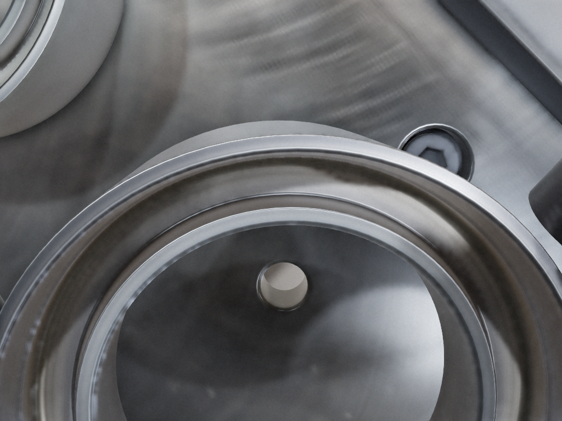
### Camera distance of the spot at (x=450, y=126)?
5.2 inches.

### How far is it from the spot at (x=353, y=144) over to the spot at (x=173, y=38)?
3.0 inches.

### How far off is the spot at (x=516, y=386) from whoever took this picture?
3.3 inches.

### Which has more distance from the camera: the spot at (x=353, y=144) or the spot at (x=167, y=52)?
The spot at (x=167, y=52).

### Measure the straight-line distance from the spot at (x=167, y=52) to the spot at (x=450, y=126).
2.3 inches.

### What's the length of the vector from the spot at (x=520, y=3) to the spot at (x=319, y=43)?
1.5 inches.

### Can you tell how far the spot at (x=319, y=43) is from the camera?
5.1 inches.

